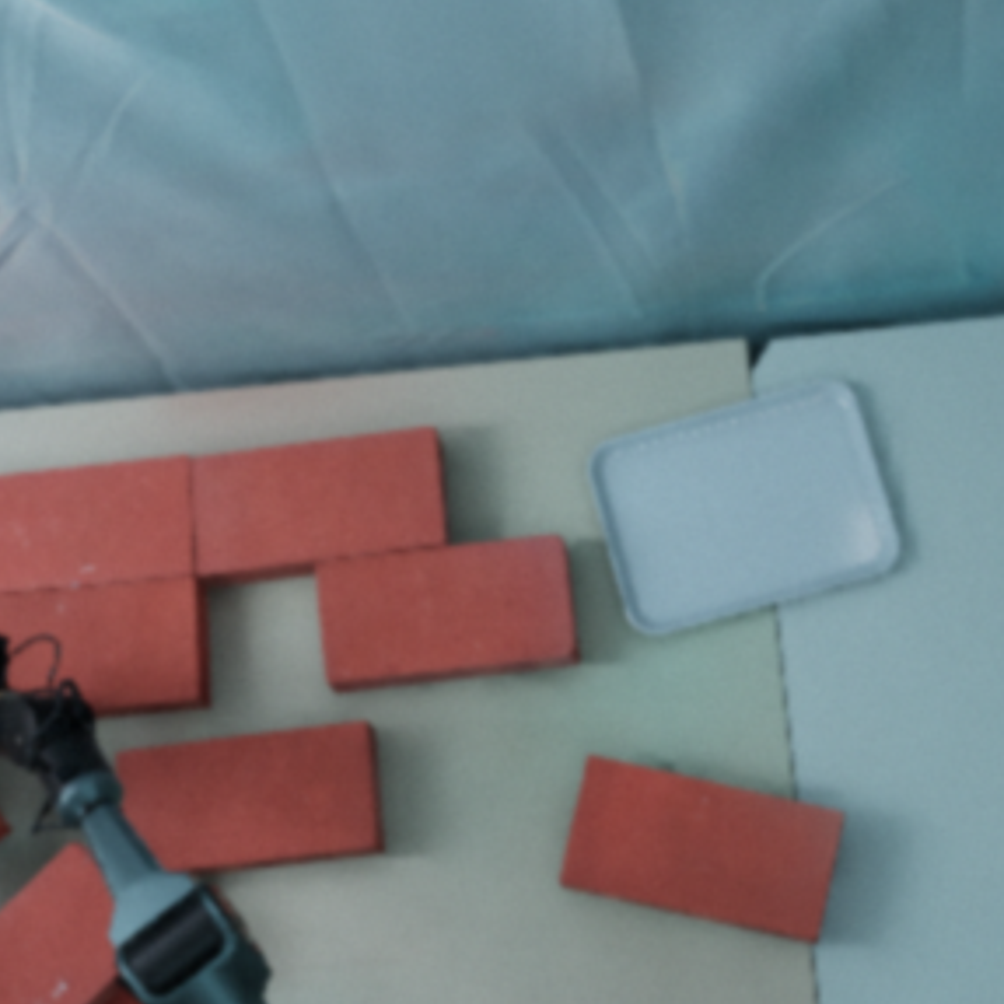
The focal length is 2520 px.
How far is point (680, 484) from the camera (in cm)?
239.6
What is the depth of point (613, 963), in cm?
230.6
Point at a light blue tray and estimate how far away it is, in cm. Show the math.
Position in the image: (732, 529)
Endpoints: (609, 544), (877, 469)
Size in pixels = sqrt((877 - 609)^2 + (544 - 469)^2) = 278 px
True size: about 26.2 cm
Depth = focal length * true size / size in pixels = 2520 * 26.2 / 278 = 237.5 cm
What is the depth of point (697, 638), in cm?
236.4
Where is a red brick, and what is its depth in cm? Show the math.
Position in the image: (274, 505)
Endpoints: (192, 524), (447, 490)
Size in pixels = sqrt((447 - 192)^2 + (524 - 490)^2) = 257 px
True size: about 24.5 cm
Depth = focal length * true size / size in pixels = 2520 * 24.5 / 257 = 240.2 cm
